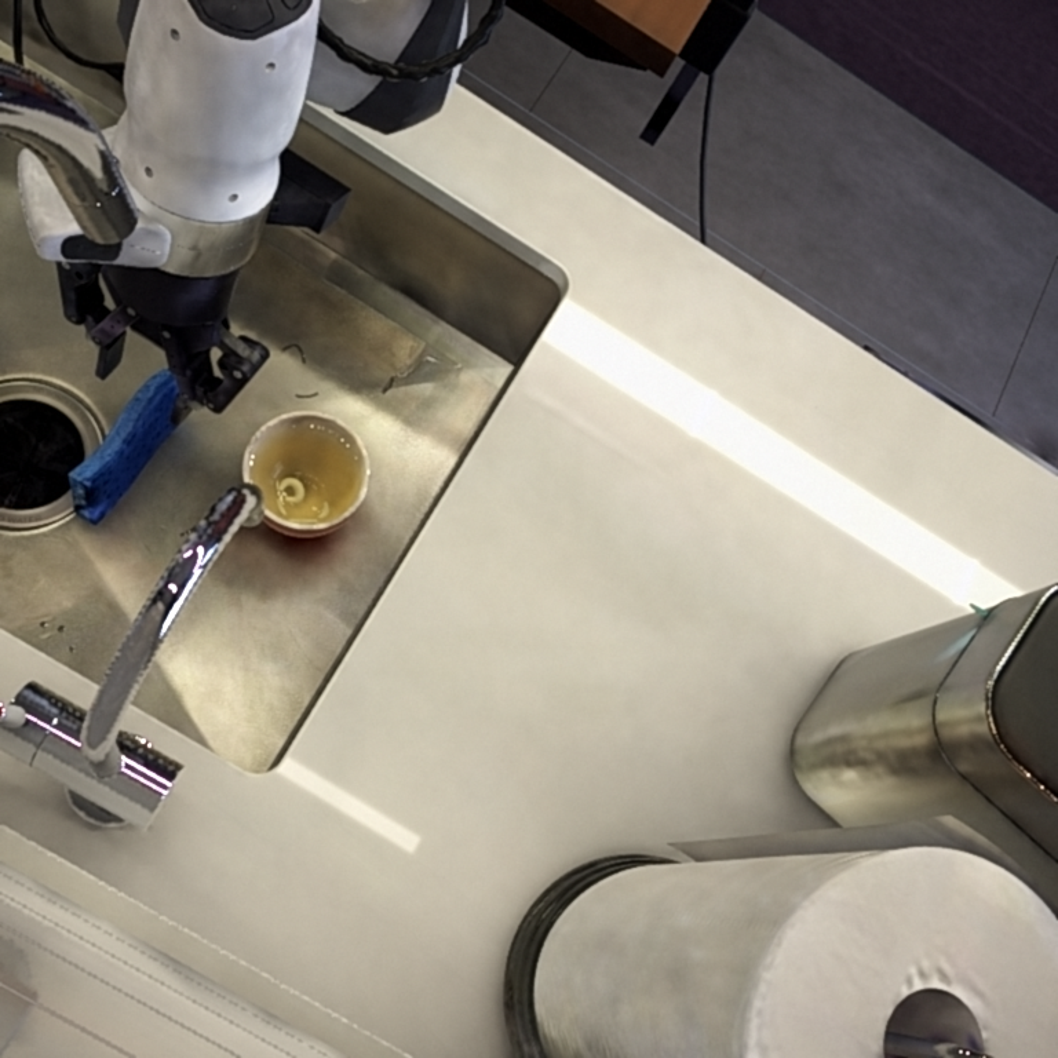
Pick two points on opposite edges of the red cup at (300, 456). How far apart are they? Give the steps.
Physical span ≈ 9.4 cm
Edges: (280, 416), (336, 528)
Apparent span = √((336 − 280)² + (528 − 416)²) = 125 px
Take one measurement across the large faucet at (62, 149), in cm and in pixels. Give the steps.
Physical span ≈ 2.8 cm
Edges: (42, 166), (95, 121)
Apparent span = √((95 − 42)² + (166 − 121)²) = 70 px
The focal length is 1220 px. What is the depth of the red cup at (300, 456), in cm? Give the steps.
Depth = focal length × physical span ÷ apparent span = 1220 × 9.4 ÷ 125 = 91.7 cm
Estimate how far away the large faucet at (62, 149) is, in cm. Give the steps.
Depth = focal length × physical span ÷ apparent span = 1220 × 2.8 ÷ 70 = 48.8 cm
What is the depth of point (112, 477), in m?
0.87
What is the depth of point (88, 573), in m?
0.89
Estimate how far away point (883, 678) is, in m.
0.75
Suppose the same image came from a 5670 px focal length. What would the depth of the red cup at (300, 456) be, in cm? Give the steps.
Depth = focal length × physical span ÷ apparent span = 5670 × 9.4 ÷ 125 = 426.4 cm
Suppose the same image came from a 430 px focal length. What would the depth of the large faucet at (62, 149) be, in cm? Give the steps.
Depth = focal length × physical span ÷ apparent span = 430 × 2.8 ÷ 70 = 17.2 cm
